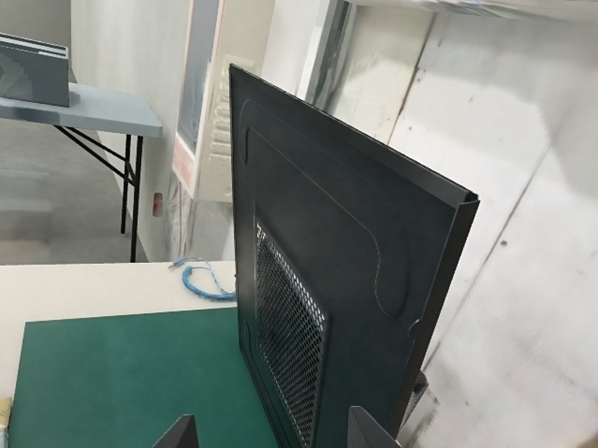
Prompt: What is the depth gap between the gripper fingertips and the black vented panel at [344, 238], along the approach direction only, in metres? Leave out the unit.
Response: 0.139

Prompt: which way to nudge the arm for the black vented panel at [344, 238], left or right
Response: right

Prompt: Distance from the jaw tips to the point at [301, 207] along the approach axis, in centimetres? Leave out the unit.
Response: 19.7

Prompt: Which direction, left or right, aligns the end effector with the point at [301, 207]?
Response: right

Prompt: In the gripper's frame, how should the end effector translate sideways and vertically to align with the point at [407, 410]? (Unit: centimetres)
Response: right by 14.3, then down by 23.3

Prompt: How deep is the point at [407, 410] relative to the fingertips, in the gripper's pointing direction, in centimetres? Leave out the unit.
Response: 24.3

